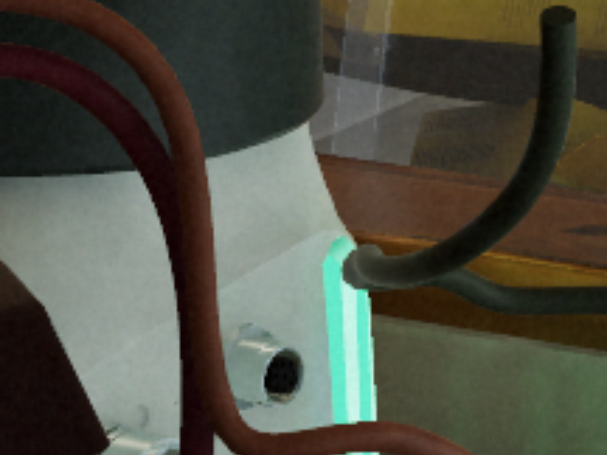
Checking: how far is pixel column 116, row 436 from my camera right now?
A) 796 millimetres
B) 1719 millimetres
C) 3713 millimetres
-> A
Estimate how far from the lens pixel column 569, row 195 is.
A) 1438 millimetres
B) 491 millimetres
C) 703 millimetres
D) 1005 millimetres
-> D
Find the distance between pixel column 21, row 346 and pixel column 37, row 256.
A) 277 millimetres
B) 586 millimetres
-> A
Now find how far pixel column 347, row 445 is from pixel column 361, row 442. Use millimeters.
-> 2 millimetres
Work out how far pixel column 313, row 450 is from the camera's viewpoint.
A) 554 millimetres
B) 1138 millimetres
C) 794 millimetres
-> A
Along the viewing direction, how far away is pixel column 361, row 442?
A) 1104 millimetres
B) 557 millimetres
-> B
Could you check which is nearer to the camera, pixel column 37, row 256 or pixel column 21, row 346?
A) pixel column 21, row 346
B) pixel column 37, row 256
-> A
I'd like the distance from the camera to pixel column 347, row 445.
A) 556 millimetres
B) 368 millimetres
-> A
